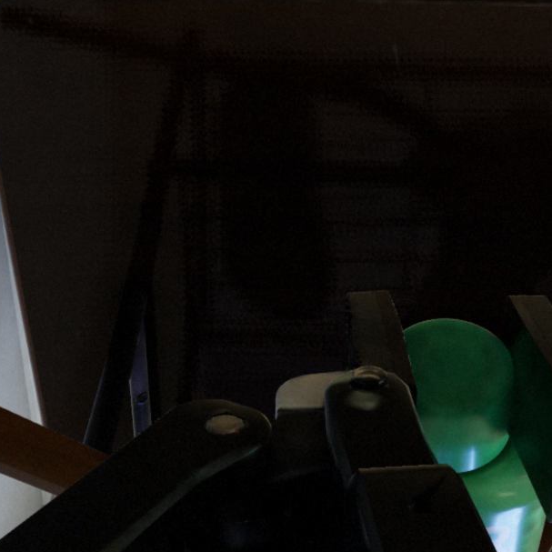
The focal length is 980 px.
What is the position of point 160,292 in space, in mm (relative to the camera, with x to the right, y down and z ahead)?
(-63, 9, 535)

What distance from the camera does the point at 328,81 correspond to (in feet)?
1.502

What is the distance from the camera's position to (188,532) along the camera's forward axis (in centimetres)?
12.6

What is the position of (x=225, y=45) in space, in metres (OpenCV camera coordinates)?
(-0.023, -0.106, 0.448)

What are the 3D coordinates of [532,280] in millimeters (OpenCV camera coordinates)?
(139, 2, 525)

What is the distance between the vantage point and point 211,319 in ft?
1.789

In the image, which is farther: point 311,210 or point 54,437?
point 311,210

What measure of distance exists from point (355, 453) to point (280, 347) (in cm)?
44.5

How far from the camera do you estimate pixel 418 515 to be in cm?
9.5

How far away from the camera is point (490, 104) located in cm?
46.3

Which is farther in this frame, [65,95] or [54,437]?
[65,95]

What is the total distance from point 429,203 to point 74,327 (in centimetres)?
21.0

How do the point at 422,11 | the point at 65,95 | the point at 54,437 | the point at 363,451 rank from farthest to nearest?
the point at 65,95
the point at 422,11
the point at 54,437
the point at 363,451

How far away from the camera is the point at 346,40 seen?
0.445 meters

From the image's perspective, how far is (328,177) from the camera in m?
0.489

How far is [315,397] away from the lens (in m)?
0.137

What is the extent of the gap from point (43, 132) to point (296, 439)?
14.99 inches

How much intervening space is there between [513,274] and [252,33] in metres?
0.193

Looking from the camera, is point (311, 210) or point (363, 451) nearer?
point (363, 451)

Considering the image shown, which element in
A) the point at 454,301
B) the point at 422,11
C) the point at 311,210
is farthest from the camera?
the point at 454,301

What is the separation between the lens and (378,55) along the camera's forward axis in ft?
1.475

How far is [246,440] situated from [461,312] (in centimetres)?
43.6

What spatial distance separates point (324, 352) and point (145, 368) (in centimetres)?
10.1
